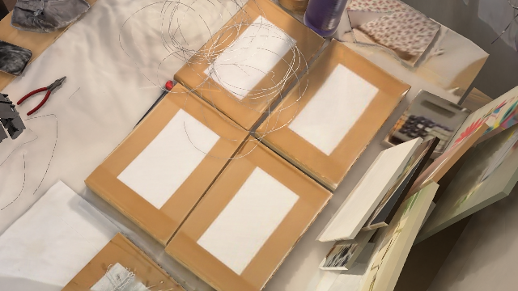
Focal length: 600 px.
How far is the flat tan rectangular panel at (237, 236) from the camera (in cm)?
141.1
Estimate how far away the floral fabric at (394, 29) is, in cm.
164.2
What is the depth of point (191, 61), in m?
1.51
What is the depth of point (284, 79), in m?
1.53
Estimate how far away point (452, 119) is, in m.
1.53
